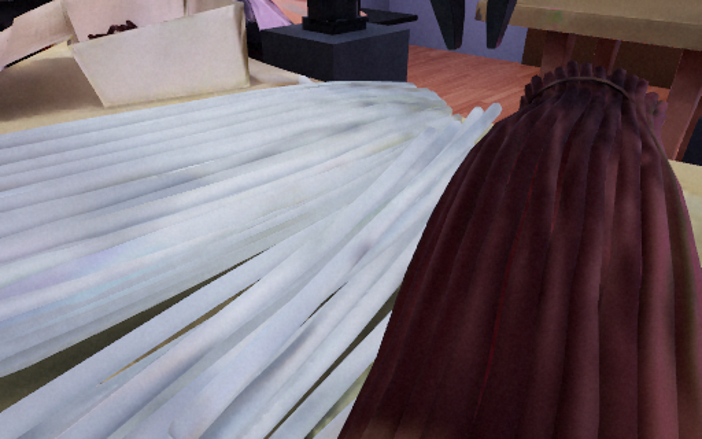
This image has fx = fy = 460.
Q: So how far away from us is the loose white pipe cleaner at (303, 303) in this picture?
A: Approximately 4.4 inches
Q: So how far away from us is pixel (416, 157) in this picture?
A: Approximately 7.0 inches
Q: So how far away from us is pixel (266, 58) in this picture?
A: Approximately 24.7 inches
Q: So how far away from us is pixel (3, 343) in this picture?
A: Approximately 4.2 inches
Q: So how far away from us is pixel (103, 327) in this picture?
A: Approximately 5.2 inches
